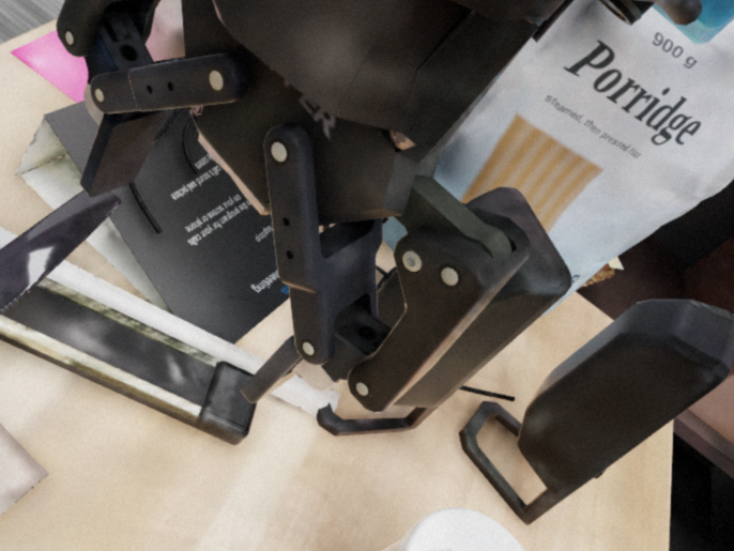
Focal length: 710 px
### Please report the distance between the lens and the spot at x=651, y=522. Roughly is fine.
54 centimeters

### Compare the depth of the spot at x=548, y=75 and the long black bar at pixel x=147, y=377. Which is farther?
the spot at x=548, y=75

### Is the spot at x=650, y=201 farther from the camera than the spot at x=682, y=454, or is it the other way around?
the spot at x=682, y=454

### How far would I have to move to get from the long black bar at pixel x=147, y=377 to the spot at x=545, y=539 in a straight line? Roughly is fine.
28 centimeters

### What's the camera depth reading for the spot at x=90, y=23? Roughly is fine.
20 centimeters

